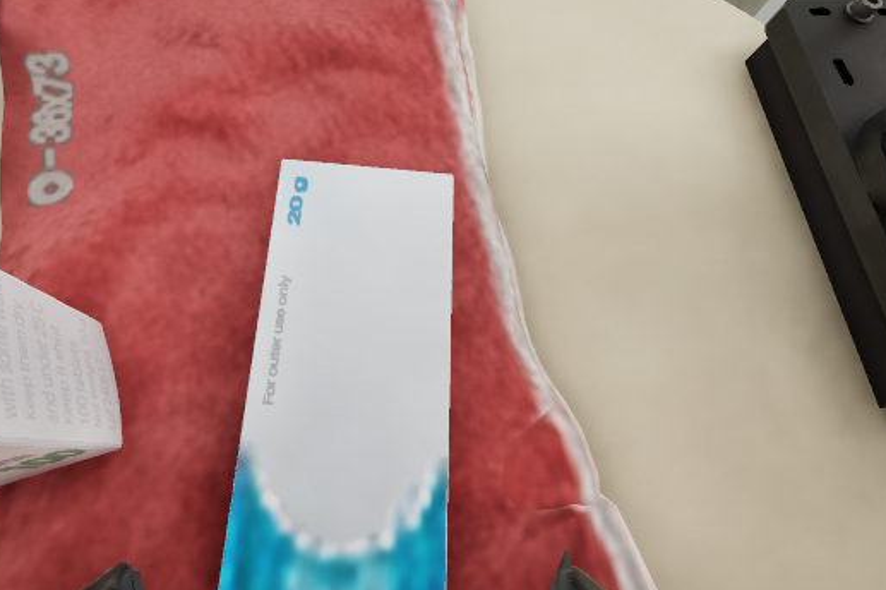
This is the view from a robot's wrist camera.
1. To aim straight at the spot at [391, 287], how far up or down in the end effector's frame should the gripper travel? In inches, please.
Up 2.0 inches
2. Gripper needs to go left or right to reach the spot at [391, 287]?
Right
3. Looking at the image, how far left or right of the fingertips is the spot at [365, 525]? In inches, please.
Right 0.1 inches
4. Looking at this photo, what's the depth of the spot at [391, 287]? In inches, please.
Approx. 5.2 inches
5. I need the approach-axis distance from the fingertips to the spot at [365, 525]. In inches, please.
Approx. 0.8 inches
